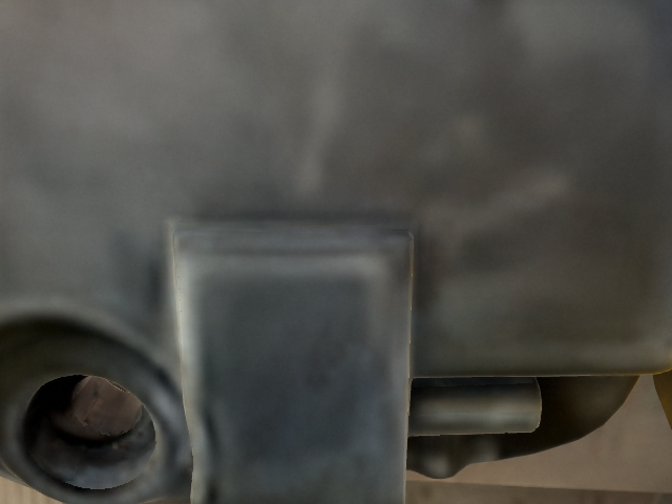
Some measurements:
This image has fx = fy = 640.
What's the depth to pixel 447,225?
Measured from the camera, pixel 447,225 is 5.8 centimetres away.
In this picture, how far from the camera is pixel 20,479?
The camera sees pixel 20,479 at a depth of 7.1 centimetres.
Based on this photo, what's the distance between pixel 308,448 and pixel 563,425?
Taking depth into account, pixel 308,448 and pixel 563,425 are 3.6 centimetres apart.
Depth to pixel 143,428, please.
The distance between the lens and pixel 143,428 is 7.3 centimetres.
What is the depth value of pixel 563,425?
The camera is separated from pixel 563,425 by 8.0 centimetres.
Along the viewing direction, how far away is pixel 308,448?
The z-distance from the camera to pixel 308,448 is 6.3 centimetres.
